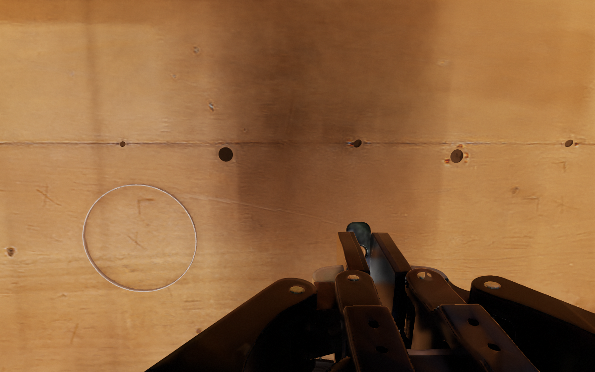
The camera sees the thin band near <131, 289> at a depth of 11.4 inches.
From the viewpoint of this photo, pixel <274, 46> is 10.3 inches away.
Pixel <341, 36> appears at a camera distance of 10.3 inches.
